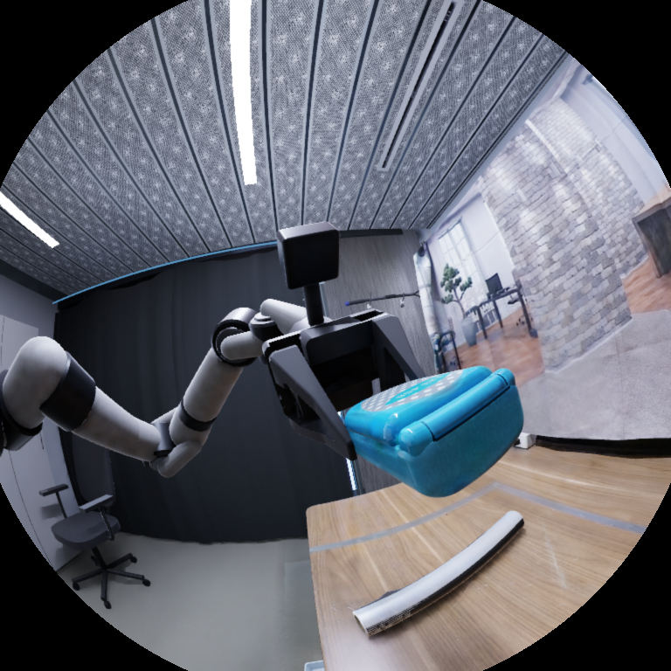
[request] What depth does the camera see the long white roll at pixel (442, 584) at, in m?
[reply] 0.198
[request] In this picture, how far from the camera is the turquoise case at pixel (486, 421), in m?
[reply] 0.065
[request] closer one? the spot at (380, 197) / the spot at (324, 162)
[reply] spot at (324, 162)
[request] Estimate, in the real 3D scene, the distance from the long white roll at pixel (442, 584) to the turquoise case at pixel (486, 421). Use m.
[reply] 0.348
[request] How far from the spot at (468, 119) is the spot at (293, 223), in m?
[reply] 1.443
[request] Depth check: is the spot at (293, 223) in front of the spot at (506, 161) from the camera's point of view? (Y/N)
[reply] N
